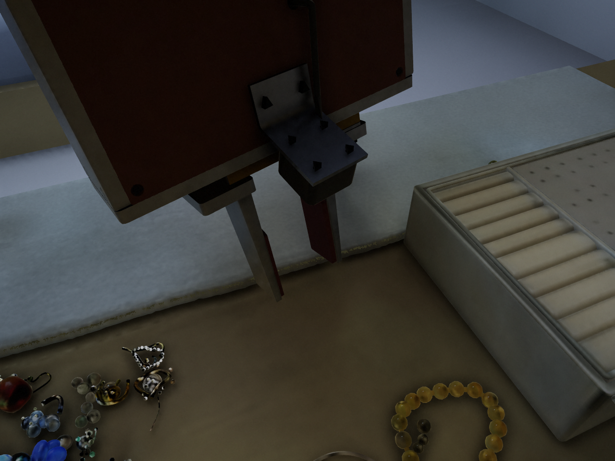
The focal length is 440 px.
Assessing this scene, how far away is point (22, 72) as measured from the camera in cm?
162.9

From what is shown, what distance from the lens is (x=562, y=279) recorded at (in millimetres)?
255

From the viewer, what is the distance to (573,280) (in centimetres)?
25.7

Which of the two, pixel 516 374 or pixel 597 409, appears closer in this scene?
pixel 597 409

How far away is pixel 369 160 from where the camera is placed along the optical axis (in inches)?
16.53

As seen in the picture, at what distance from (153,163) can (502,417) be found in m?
0.229

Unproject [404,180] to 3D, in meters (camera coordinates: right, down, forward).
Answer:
(0.088, -0.045, 0.397)

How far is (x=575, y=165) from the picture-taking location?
331 millimetres

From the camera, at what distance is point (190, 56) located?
0.491 feet

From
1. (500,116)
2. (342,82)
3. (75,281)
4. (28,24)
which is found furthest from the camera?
(500,116)

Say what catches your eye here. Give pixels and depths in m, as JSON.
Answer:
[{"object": "translucent bead earring", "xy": [79, 383], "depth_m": 0.270}, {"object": "red stone earring", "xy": [22, 393], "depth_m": 0.261}, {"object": "white jewelry box", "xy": [556, 387], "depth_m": 0.234}, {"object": "rhinestone heart earring", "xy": [153, 346], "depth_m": 0.288}, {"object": "blue crystal earring", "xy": [51, 421], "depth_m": 0.248}, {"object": "round gray stone earring", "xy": [149, 382], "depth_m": 0.270}]

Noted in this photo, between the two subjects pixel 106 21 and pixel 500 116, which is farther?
pixel 500 116

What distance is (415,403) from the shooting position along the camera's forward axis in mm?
254

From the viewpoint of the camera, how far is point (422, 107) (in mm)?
489

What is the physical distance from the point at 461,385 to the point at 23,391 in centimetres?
26.0

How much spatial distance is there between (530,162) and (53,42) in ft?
1.053

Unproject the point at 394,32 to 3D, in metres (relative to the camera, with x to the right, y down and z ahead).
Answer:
(0.039, -0.089, 0.198)

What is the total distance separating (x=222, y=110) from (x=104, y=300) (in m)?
0.203
